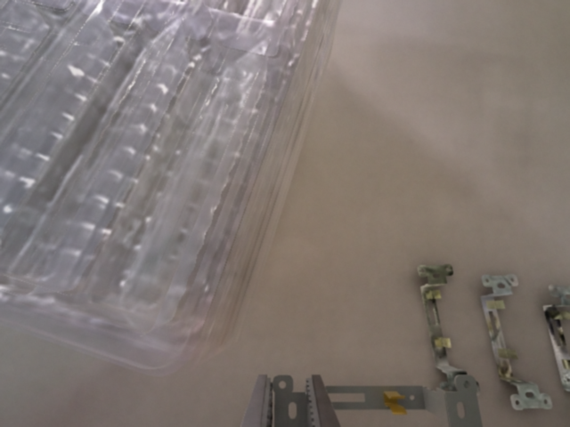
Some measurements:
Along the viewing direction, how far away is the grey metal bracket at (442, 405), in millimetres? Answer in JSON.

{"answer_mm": 146}

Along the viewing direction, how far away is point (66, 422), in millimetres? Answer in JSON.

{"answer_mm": 240}

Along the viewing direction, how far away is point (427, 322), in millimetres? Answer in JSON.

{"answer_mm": 265}

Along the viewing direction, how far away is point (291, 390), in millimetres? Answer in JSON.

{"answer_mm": 145}

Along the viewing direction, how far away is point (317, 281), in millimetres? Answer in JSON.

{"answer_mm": 277}

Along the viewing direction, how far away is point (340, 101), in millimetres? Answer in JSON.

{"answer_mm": 343}

